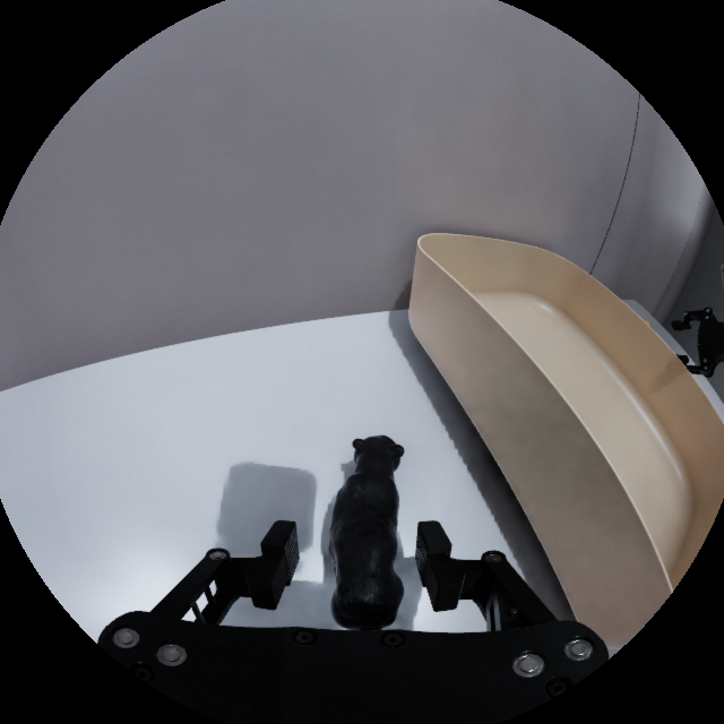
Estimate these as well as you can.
Am I right that the black panther toy located at (373, 557) is closer to the camera than the point at (259, 367), or not? Reply YES or NO. YES
What's the depth of the point at (253, 386) in this frame? No need to be exact. 18 cm
Which of these is closer to the viewer: the point at (477, 322) or the point at (537, 332)? the point at (477, 322)
Estimate how far the point at (537, 332) lies from the black panther toy located at (373, 557) in the physical scene. No need to be exact. 29 cm
what's the real distance the point at (477, 441) to the point at (253, 386)
No need to be exact. 16 cm
Find the real distance, not the image one, between the point at (477, 322) and the point at (259, 367). No need to be exact. 15 cm
Depth to the point at (199, 544), please. No need to be exact. 10 cm
How far is the point at (376, 467) away from the point at (199, 544)? No need to be exact. 10 cm
